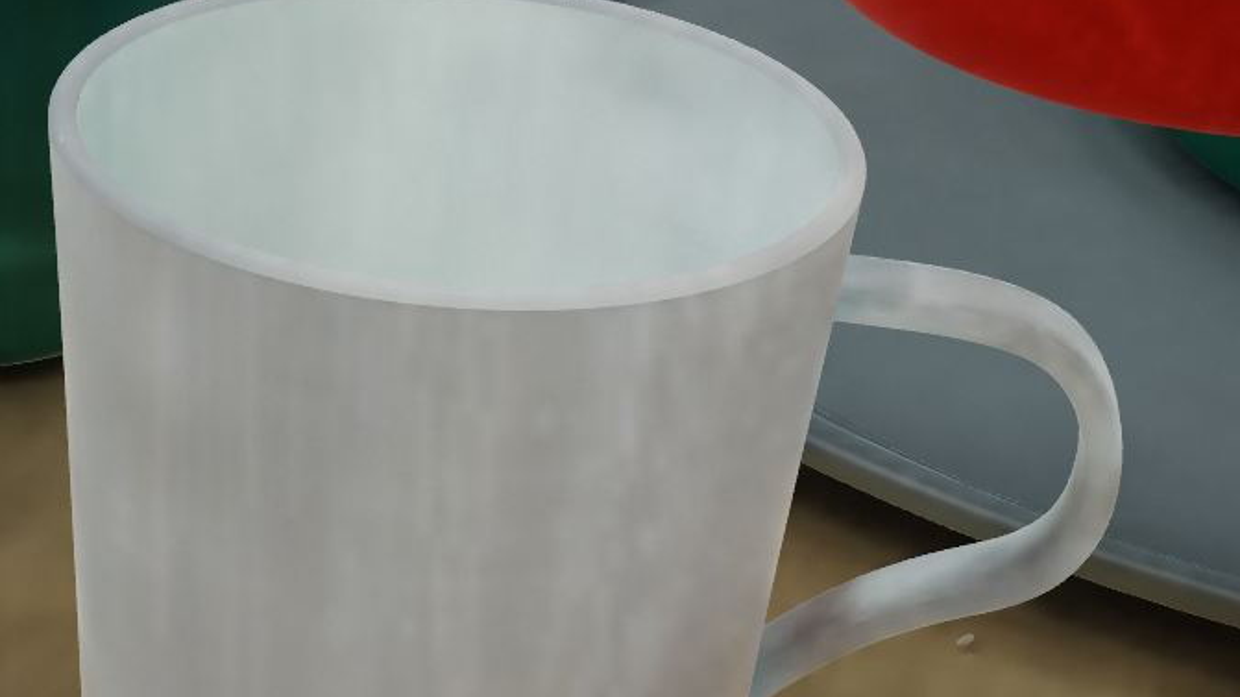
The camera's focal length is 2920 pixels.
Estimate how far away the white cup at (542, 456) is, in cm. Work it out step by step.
Real size ≈ 9.5 cm
Edges: (68, 456), (1121, 456)
Apparent size = 1121 - 68 = 1053 px
Distance from the camera = focal length × real size / apparent size = 2920 × 9.5 / 1053 = 26.3 cm
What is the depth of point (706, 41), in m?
0.286
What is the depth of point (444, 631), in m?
0.248
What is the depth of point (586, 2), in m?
0.291
